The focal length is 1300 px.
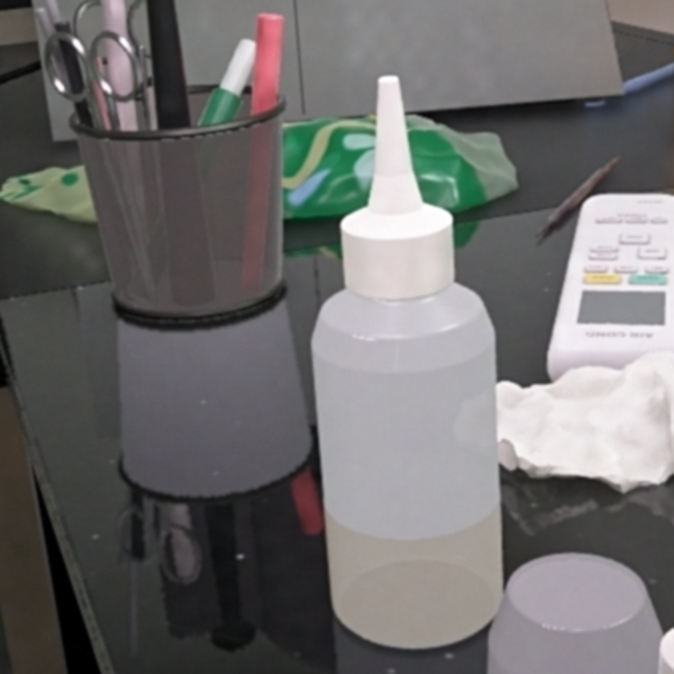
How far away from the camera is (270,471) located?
0.385m

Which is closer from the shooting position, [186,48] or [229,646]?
[229,646]

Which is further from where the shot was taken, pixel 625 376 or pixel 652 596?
pixel 625 376

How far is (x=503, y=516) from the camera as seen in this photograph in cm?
35.2

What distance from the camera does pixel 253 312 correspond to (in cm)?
50.9

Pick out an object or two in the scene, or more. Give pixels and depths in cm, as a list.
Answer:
- squeeze bottle (420, 495): 28.4 cm
- holder cup (144, 187): 48.0 cm

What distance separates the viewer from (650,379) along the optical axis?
14.88 inches

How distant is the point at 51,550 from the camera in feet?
1.747

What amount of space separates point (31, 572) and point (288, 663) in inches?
45.56

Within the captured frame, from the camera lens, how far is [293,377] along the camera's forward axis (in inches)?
17.61

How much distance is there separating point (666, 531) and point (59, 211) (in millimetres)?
404

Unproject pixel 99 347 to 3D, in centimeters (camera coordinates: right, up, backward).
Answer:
(-8.9, -0.4, -48.6)

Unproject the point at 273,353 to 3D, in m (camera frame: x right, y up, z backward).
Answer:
(-0.023, -0.006, -0.468)

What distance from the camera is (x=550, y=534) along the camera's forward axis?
342 mm

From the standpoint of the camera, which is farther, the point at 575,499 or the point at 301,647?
the point at 575,499

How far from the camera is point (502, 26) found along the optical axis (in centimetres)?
77.0

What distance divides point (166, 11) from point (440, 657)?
0.895 feet

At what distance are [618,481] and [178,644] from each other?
12.9 cm
